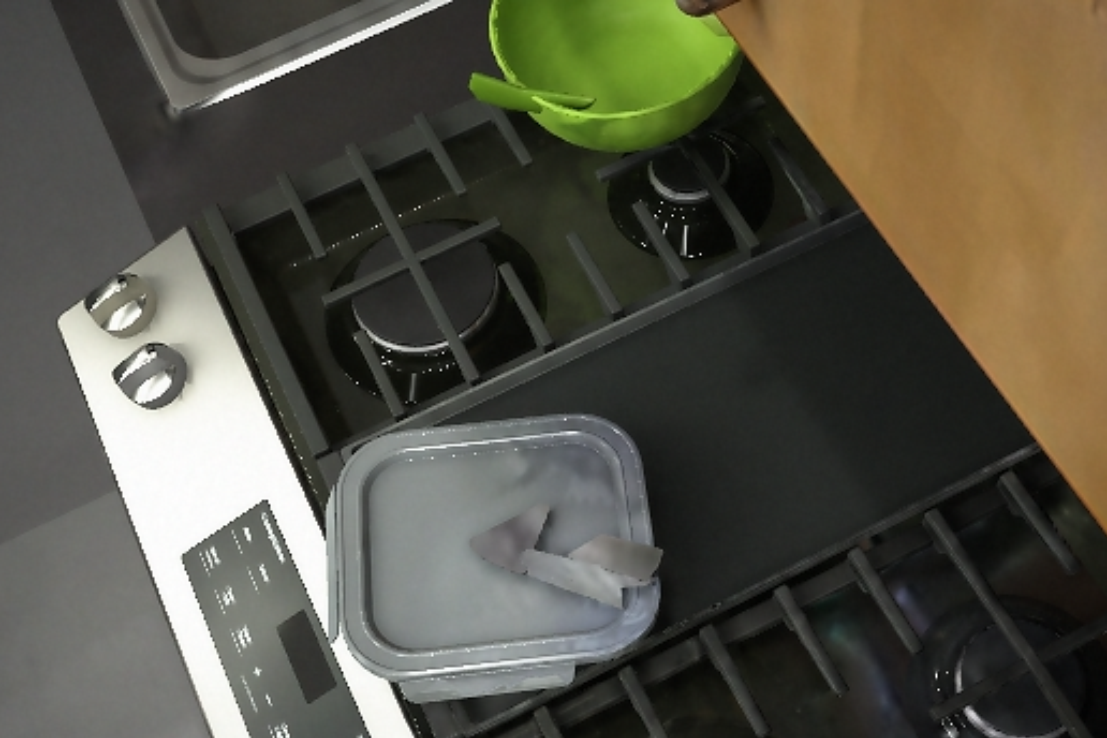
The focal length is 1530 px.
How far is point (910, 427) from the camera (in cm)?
105.9
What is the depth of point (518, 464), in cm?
100.6
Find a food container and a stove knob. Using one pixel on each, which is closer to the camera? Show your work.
Food container: at (601, 571), depth: about 95.0 cm
Stove knob: at (108, 305), depth: about 116.6 cm
Compare the depths: 95.0 < 116.6
Closer to the camera: food container
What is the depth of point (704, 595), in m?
1.013
